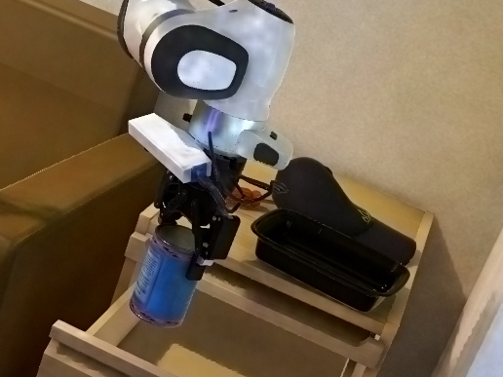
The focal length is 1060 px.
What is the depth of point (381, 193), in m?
1.952
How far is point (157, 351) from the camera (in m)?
1.570
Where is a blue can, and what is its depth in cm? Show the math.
Location: (159, 308)
Edge pixels: (152, 324), (186, 227)
Size in pixels = √((186 - 152)² + (324 - 227)²) = 103 px
Physical size ≈ 13.4 cm
Distance from the camera = focal length · physical size / size in pixels = 1060 · 13.4 / 103 = 137.9 cm
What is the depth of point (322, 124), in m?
1.966
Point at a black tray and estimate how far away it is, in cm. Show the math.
Location: (342, 265)
Edge pixels: (252, 223), (394, 294)
Size in pixels = √((394 - 252)² + (294 - 223)²) = 159 px
Physical size ≈ 22.3 cm
Distance from the camera = focal length · physical size / size in pixels = 1060 · 22.3 / 159 = 148.7 cm
